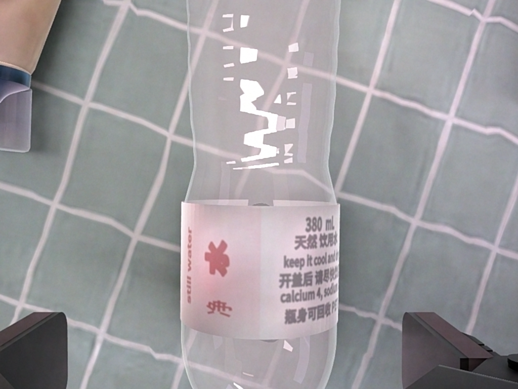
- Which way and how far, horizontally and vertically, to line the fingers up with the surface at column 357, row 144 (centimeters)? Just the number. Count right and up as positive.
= (5.0, 6.0)
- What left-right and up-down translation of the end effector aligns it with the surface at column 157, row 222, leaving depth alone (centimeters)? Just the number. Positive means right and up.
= (-3.9, 2.5)
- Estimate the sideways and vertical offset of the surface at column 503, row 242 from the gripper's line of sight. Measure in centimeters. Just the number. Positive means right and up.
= (11.5, 1.6)
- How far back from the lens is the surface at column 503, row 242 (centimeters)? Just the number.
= 22.8
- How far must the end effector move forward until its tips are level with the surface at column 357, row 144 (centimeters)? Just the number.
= 9.2
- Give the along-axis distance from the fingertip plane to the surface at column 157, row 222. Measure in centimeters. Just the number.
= 9.1
